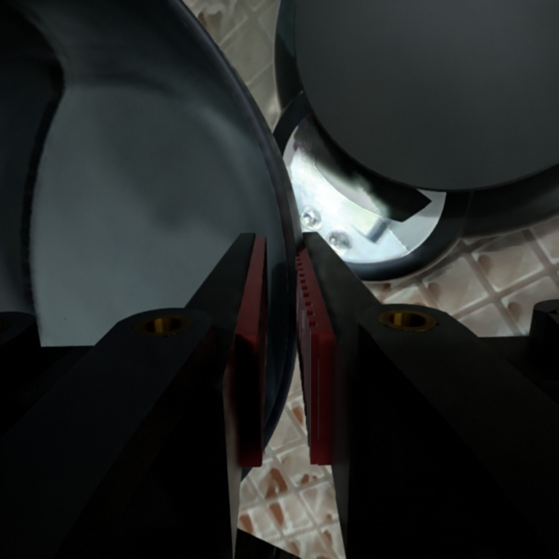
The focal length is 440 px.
What is the depth value of the point at x=46, y=207 in cm? Round it. Reply in plain English.
19 cm from the camera.
Is the point at x=163, y=105 at a shallower depth than the point at x=217, y=303?
no
Next: the point at x=324, y=152 or the point at x=236, y=522, which is closer to the camera? Reply in plain English.
The point at x=236, y=522 is closer to the camera.
Give me the range from the camera to the point at x=1, y=84. (Unit: cm) Round it. Reply in plain English.
Looks like 17 cm.
How far from the camera would you say the point at x=0, y=76 is in cm? Round it. Reply in plain English.
The camera is 17 cm from the point at x=0, y=76.
how far apart the point at x=324, y=152 and the point at x=0, y=76
(Unit: cm) Round it. Reply in plain English.
13 cm
